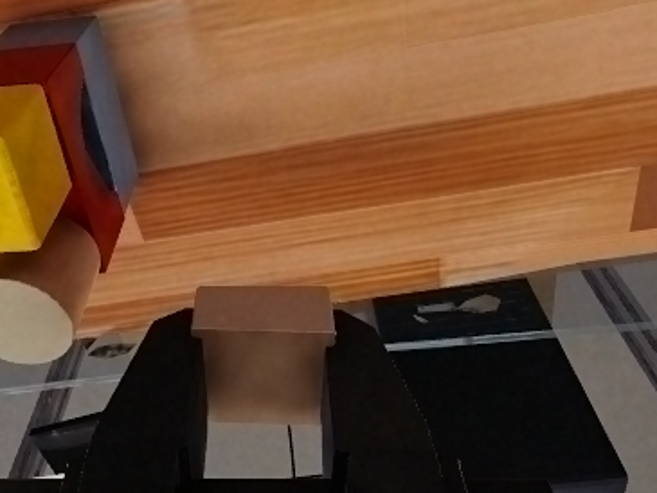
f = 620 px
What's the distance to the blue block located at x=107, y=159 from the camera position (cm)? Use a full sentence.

From the lens, the blue block located at x=107, y=159 is about 18.9 centimetres away.

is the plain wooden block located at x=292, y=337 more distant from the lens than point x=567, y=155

No.

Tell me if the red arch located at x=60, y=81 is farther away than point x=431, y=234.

No.

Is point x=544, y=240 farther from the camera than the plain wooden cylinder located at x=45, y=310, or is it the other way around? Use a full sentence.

For point x=544, y=240 versus the plain wooden cylinder located at x=45, y=310, the deeper object is point x=544, y=240.

